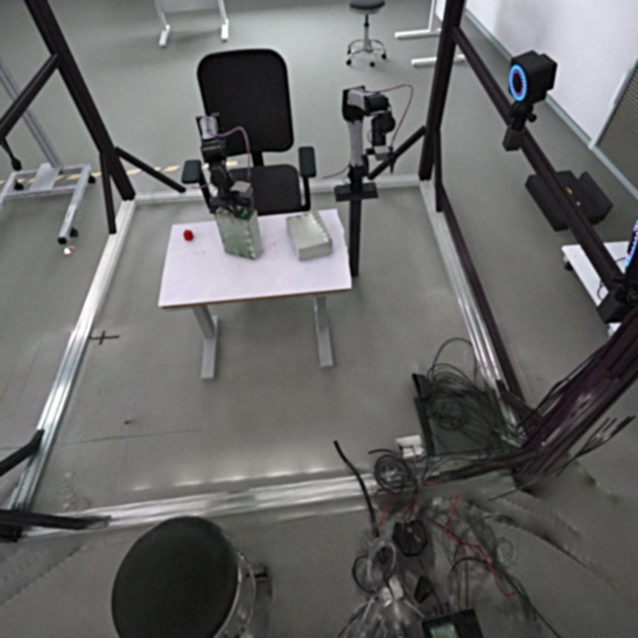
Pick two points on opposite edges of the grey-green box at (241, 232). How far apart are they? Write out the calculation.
Real span ~ 17.1 cm
Opposite edges: (220, 236), (259, 230)
Span in the image = sqrt((259 - 220)**2 + (236 - 230)**2) = 39 px
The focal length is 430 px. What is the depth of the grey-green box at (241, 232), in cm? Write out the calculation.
Depth = focal length * real span / span in the image = 430 * 17.1 / 39 = 188.5 cm
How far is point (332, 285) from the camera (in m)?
1.760
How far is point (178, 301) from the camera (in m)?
1.744
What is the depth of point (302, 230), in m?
1.851
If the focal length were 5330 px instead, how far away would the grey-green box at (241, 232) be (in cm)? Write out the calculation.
Depth = focal length * real span / span in the image = 5330 * 17.1 / 39 = 2337.0 cm
